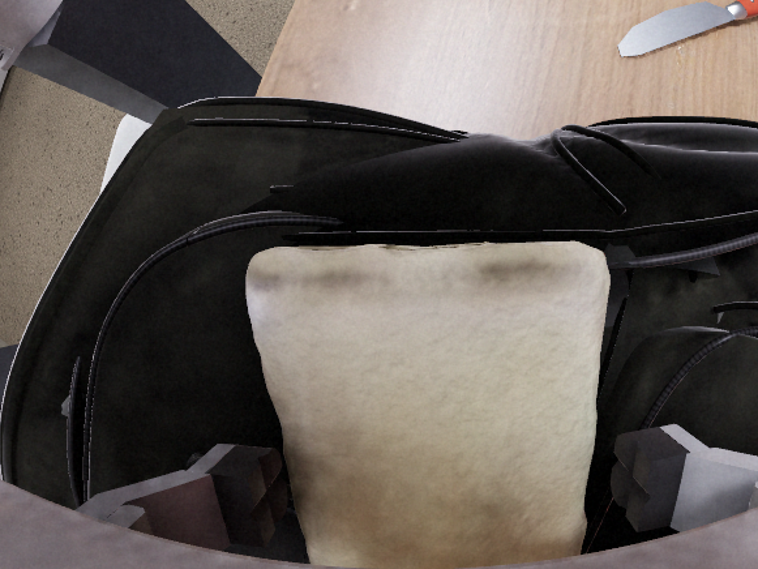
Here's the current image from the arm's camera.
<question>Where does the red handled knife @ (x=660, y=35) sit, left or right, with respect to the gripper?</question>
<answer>right</answer>
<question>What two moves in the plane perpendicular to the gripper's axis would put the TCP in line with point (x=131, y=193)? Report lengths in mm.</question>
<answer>89 mm to the left and 68 mm up</answer>
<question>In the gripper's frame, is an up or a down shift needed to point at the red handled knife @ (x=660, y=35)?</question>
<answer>up</answer>
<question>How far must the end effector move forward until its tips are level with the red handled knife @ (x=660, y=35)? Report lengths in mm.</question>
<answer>138 mm</answer>
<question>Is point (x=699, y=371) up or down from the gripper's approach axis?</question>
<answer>up</answer>
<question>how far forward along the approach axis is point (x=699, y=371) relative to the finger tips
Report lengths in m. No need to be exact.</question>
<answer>0.01 m</answer>
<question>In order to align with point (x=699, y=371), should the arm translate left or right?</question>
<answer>right</answer>
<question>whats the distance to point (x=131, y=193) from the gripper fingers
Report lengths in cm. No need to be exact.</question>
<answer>11 cm</answer>
